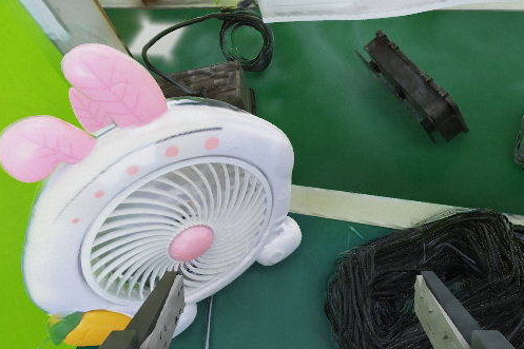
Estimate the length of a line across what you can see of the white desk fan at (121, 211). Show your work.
Physical span ~ 24.0 cm
Endpoints: (28, 217), (289, 202)
Span in pixels = sqrt((289 - 28)**2 + (217 - 202)**2) = 261 px
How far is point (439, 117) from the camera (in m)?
0.492
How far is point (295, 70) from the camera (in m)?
0.704
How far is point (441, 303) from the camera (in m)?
0.127
